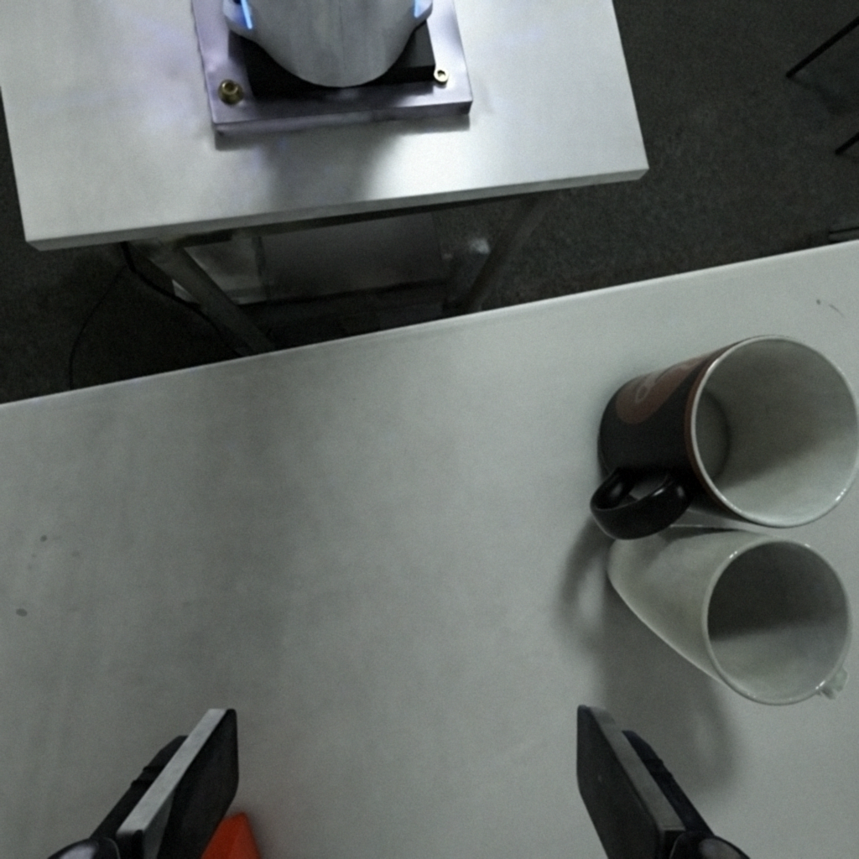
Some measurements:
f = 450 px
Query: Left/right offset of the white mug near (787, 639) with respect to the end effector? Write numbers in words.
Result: right one hundred seventy-eight millimetres
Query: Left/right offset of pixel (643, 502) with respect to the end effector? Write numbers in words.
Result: right one hundred six millimetres
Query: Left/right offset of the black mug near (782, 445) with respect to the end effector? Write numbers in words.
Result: right two hundred four millimetres
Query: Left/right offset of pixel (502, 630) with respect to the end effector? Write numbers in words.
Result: right fifty millimetres
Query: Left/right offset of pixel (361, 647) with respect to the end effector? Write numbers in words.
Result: left thirty-five millimetres
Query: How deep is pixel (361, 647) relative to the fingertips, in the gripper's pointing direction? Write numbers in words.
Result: one hundred forty-two millimetres
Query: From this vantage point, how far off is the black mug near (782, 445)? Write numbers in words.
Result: two hundred fifty-five millimetres
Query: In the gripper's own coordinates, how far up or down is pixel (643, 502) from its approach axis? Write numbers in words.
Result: up forty-four millimetres
